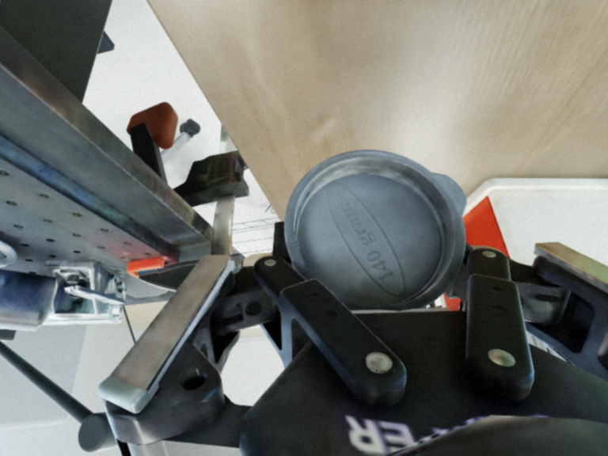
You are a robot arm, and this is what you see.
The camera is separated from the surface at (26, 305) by 24.1 centimeters.
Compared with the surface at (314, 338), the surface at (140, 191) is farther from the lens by 13.9 centimeters.
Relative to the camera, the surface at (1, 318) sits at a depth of 23.2 centimeters.
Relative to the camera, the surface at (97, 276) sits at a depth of 30.4 centimeters.
